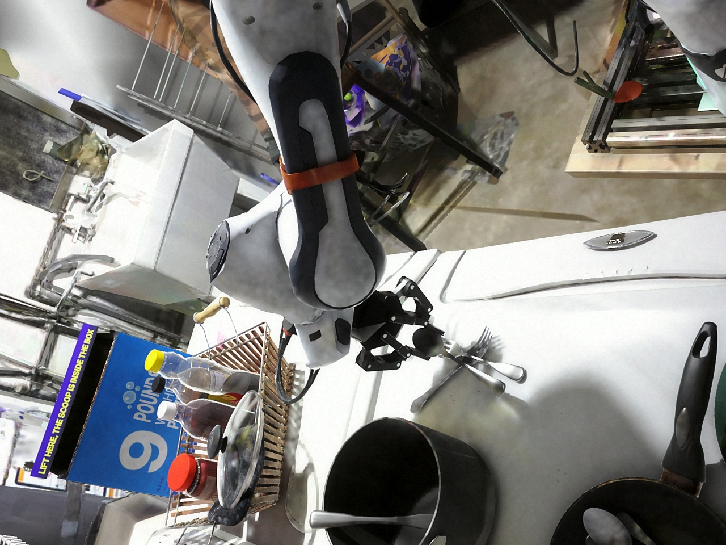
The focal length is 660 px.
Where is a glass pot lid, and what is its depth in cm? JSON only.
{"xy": [242, 442], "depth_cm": 99.7}
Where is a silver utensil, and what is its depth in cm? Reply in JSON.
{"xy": [499, 367], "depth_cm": 85.6}
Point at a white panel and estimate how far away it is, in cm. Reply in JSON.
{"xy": [538, 269], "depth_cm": 92.0}
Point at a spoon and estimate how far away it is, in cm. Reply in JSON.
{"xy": [434, 348], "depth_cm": 91.0}
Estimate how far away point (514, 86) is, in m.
2.452
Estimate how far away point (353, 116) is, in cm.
252.2
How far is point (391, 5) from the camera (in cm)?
250.6
